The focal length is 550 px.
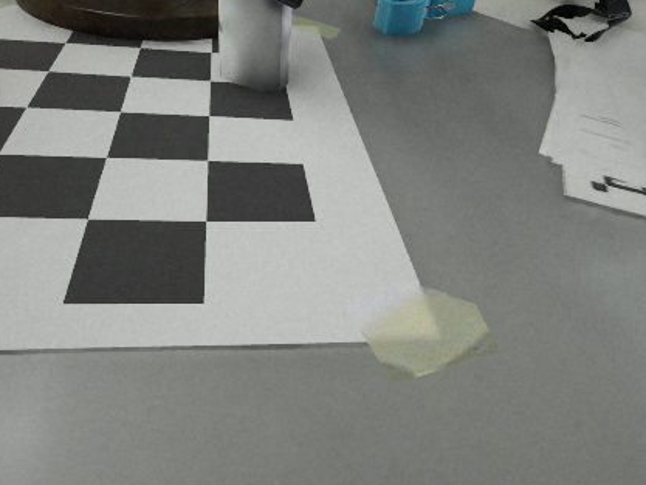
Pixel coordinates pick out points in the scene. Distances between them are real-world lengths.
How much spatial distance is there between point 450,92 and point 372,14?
13.9 centimetres

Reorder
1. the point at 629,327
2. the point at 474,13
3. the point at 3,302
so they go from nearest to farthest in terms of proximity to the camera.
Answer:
the point at 3,302 < the point at 629,327 < the point at 474,13

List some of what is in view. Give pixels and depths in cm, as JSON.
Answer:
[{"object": "blue clip", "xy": [391, 14], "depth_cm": 37.7}, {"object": "small grey bottle", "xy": [245, 56], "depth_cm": 27.8}]

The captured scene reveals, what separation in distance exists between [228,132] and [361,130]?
6.7 centimetres

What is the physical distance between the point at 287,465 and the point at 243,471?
0.010 meters

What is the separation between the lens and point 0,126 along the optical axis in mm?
229

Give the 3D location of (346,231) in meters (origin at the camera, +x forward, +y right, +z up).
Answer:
(0.204, 0.009, 0.004)

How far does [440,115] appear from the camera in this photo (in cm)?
29.7

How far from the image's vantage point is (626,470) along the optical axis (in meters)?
0.146

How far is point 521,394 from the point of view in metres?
0.160

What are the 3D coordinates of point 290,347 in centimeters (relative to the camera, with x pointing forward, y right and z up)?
(16.2, -1.0, -3.1)

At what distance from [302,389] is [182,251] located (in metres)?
0.065

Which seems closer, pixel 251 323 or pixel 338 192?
pixel 251 323

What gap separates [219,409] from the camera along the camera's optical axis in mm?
143

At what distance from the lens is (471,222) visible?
0.731 ft

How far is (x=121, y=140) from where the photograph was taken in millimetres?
232

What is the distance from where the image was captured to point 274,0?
0.257m

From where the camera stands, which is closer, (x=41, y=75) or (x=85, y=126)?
(x=85, y=126)
